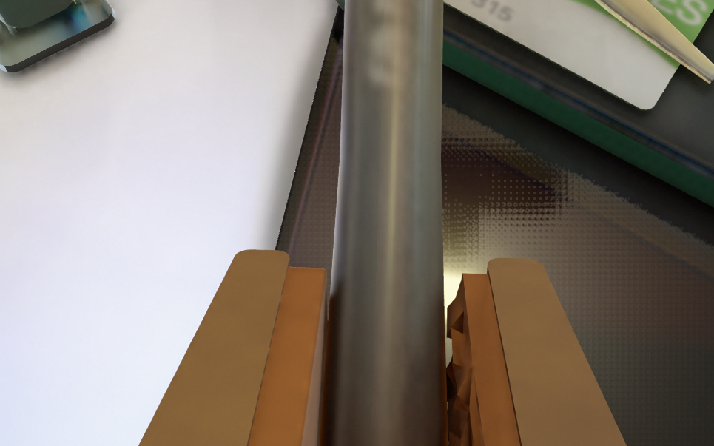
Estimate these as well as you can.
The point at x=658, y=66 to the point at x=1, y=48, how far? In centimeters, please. 16.9 centimeters
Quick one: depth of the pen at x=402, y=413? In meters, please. 0.060 meters
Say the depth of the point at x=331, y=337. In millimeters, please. 65 millimeters
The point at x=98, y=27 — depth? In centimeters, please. 22.3 centimeters
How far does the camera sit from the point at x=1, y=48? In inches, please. 8.4 inches
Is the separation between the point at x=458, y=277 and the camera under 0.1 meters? no
